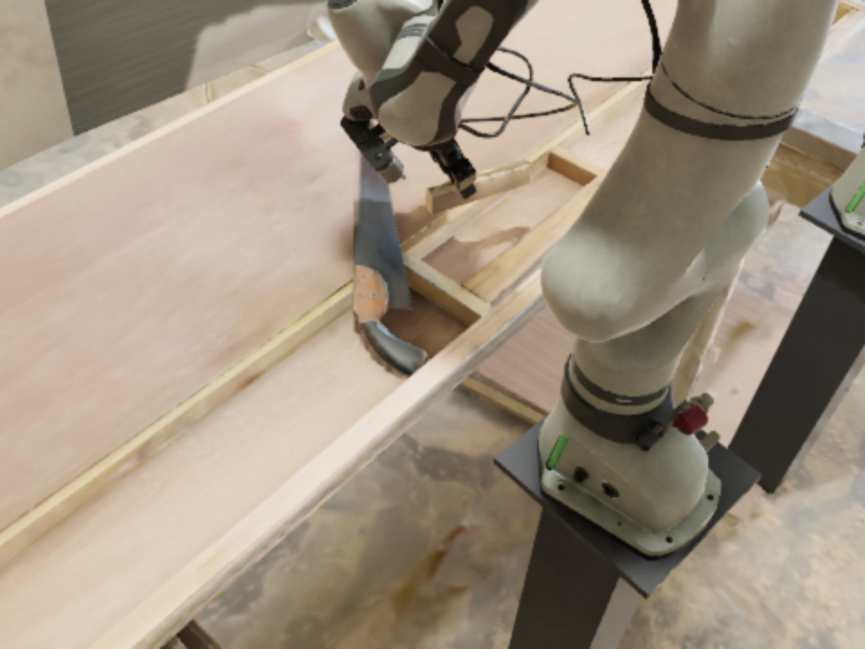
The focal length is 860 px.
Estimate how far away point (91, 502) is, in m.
1.00
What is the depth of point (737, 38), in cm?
58.0
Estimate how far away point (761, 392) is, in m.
1.74
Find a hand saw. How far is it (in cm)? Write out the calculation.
Position in the image: (382, 264)
Edge pixels: (353, 268), (403, 256)
Span in the image = sqrt((403 - 353)^2 + (268 - 256)^2) = 51 px
Physical span: about 7.7 cm
Depth = focal length * physical span / span in the image = 860 * 7.7 / 51 = 129.8 cm
